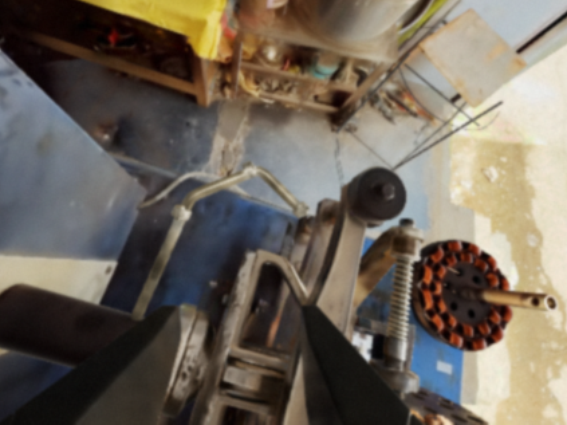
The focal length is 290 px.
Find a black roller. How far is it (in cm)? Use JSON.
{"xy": [370, 205], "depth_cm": 17.4}
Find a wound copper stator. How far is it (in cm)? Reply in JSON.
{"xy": [471, 310], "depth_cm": 35.8}
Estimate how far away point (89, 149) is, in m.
0.211
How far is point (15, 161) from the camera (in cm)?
14.9
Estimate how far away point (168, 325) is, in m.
0.067
